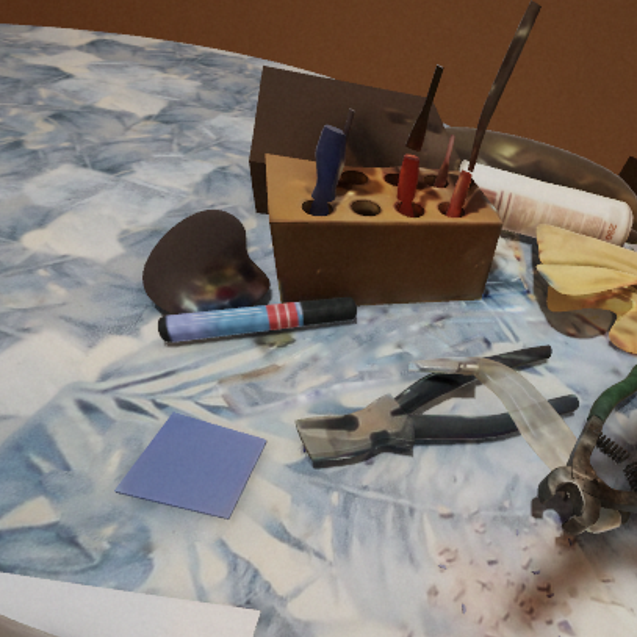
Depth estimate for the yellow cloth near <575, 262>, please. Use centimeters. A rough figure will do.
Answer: ~36 cm.
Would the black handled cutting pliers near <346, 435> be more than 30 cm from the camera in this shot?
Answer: No.
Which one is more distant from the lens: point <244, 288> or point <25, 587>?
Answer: Point <244, 288>.
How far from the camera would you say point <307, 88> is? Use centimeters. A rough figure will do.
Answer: ~56 cm.
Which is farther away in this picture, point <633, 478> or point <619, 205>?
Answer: Point <619, 205>.
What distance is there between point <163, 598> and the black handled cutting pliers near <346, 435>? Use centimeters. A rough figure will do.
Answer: ~12 cm.
